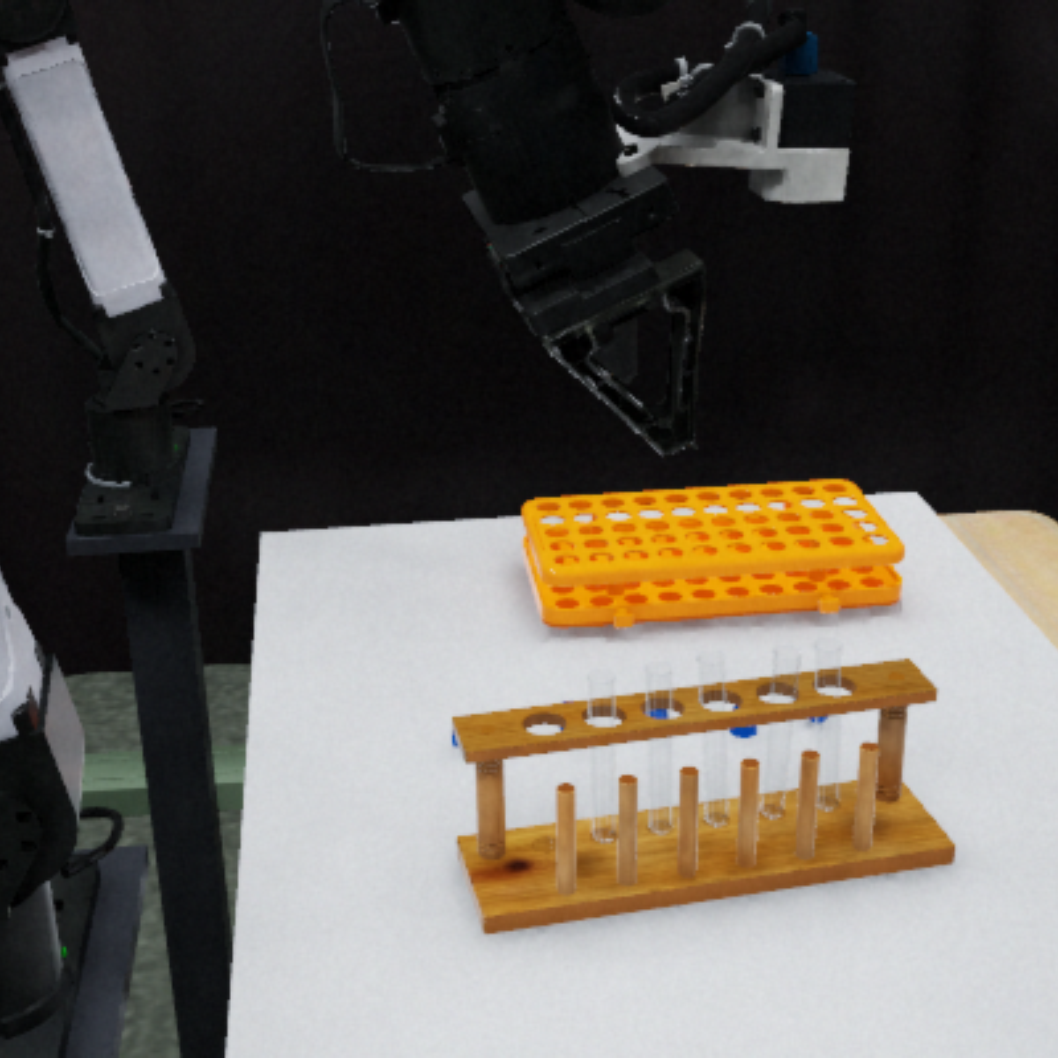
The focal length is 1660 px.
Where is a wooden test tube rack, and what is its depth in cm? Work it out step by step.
Pixel: (514, 876)
Endpoints: (476, 824), (904, 768)
Size in the image = √((904 − 476)² + (824 − 768)²) = 432 px
True size ≈ 22.3 cm
Distance from the camera = focal length × true size / size in the image = 1660 × 22.3 / 432 = 85.7 cm
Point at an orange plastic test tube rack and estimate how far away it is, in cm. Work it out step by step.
Pixel: (612, 575)
Endpoints: (524, 565), (901, 541)
Size in the image = √((901 − 524)² + (565 − 541)²) = 378 px
True size ≈ 25.1 cm
Distance from the camera = focal length × true size / size in the image = 1660 × 25.1 / 378 = 110.2 cm
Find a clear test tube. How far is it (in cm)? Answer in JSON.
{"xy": [601, 781], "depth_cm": 81.2}
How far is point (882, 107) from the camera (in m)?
2.020
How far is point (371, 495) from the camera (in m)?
2.209
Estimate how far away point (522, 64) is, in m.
0.573
